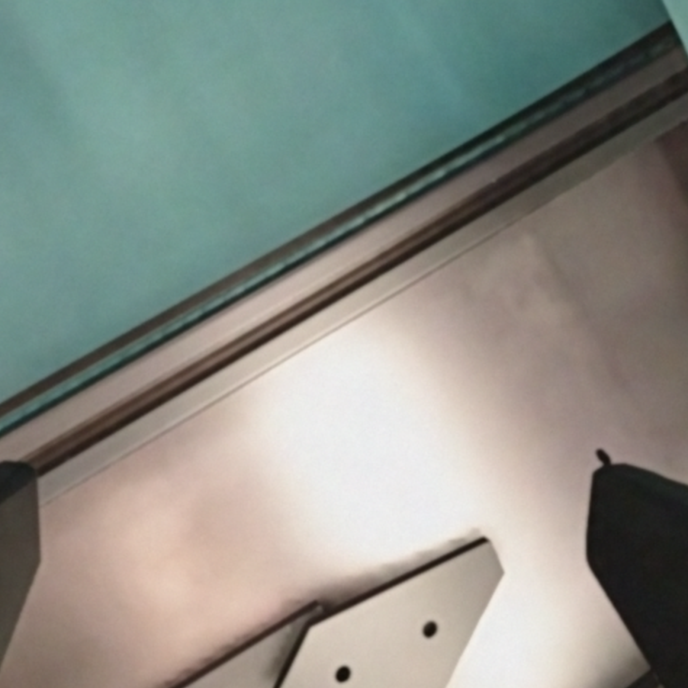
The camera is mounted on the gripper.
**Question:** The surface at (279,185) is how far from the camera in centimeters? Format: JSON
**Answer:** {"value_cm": 18.8}

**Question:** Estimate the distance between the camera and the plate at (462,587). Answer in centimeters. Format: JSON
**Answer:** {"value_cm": 22.9}

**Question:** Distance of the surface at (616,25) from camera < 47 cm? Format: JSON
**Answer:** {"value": true}

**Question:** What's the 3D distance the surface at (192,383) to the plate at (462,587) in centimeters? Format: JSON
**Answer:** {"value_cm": 10.2}

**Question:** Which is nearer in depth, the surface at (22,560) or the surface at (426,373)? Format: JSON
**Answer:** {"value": "surface at (22,560)"}

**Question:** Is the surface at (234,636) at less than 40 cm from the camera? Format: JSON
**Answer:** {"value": true}

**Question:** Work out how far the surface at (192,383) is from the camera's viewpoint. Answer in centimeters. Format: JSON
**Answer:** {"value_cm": 18.0}

